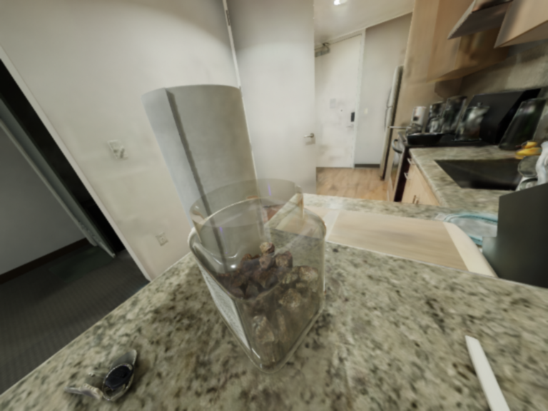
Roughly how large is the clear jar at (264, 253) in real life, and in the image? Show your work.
Actual span: about 19.4 cm
Endpoints: (233, 183), (303, 338)
Apparent span = sqrt((303 - 233)^2 + (338 - 183)^2) = 170 px
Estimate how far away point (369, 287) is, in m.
0.24
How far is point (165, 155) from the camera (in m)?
0.23
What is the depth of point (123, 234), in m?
1.21
